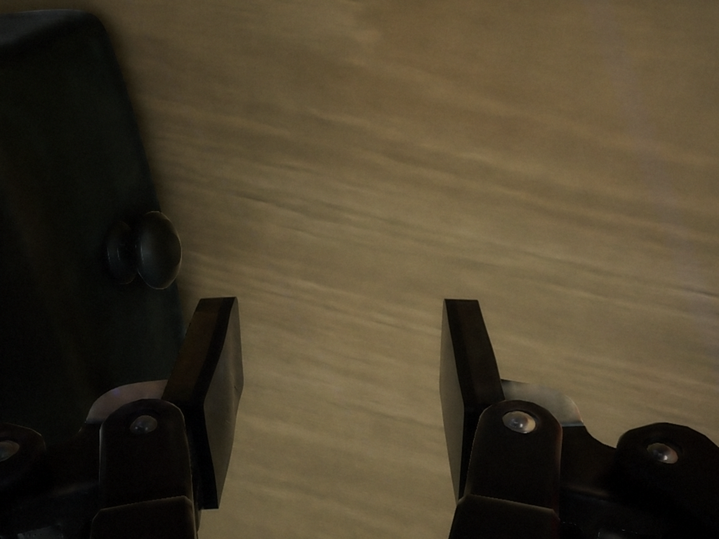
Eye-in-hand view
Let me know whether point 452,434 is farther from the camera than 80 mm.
Yes.

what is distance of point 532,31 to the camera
220 mm.

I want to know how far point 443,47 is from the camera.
229 mm.

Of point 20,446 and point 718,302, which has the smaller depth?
Point 20,446.

